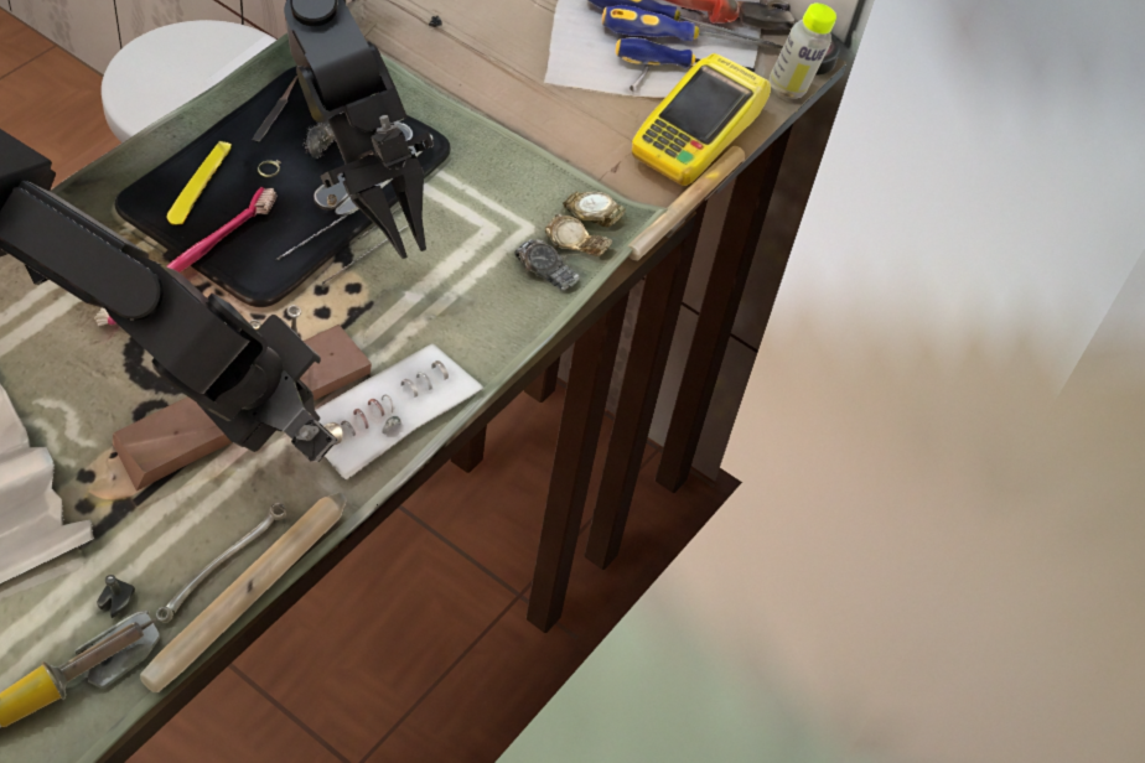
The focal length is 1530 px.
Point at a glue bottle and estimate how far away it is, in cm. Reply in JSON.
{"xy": [809, 43], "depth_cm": 167.1}
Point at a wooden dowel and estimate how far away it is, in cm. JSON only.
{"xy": [270, 571], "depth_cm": 127.6}
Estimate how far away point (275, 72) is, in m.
1.715
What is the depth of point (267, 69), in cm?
171.7
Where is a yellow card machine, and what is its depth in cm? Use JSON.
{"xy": [719, 108], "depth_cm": 164.4}
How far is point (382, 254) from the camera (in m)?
1.551
